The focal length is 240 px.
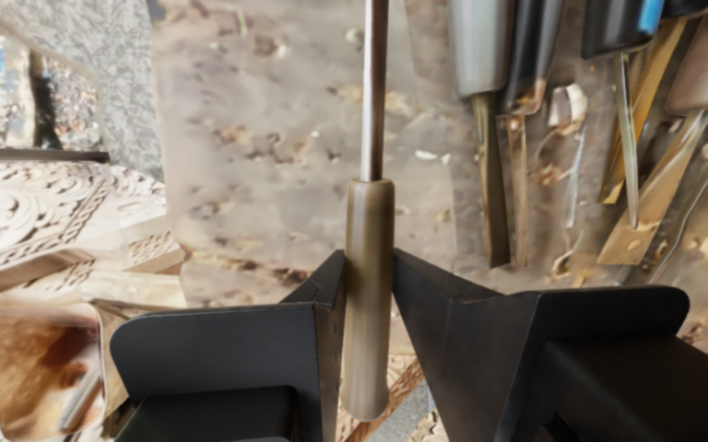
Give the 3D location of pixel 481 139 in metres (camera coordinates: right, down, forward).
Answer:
(0.063, -0.040, 0.117)

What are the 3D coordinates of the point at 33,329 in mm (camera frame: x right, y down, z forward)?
(-952, 322, 705)

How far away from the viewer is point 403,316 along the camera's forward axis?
9.1 centimetres

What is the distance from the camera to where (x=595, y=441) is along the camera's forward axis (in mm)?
32

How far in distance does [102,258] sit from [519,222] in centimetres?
115.1

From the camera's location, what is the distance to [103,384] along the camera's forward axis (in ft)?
2.066

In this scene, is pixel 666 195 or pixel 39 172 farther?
pixel 39 172

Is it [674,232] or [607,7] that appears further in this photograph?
[674,232]

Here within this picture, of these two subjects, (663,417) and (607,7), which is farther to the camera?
(607,7)

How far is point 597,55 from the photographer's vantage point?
0.110 m

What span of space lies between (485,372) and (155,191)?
1.101 meters

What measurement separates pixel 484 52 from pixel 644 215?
0.425 ft

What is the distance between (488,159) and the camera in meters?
0.119

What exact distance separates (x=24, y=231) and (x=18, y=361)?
0.371 metres

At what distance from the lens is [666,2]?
104mm

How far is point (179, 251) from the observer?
0.868m

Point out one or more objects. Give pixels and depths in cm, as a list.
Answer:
- olive-brown handled chisel (372,389): 11.1 cm

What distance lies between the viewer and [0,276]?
2.175 ft
